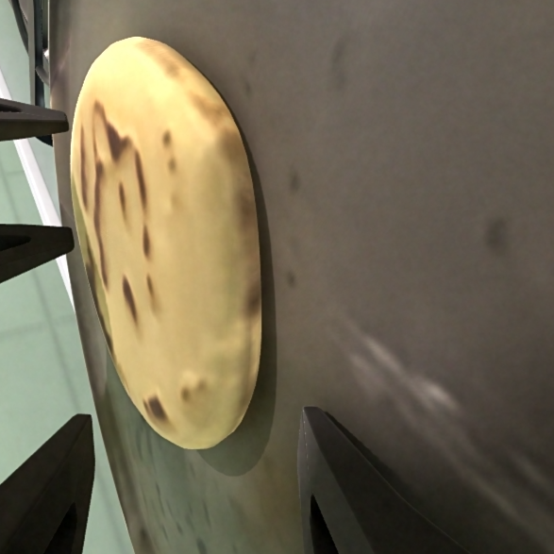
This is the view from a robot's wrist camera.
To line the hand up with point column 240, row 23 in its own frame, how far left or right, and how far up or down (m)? right: 0.008, then up: 0.071
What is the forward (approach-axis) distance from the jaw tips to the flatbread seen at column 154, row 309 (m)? 0.030
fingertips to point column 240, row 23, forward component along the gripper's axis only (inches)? 1.3
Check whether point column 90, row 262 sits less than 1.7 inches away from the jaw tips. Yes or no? no
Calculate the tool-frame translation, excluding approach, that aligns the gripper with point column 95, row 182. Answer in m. left: 0.030, then up: 0.025
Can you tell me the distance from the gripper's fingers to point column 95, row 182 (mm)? 78
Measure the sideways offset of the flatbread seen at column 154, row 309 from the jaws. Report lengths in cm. left: 1.1
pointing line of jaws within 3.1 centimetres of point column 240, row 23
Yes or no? no
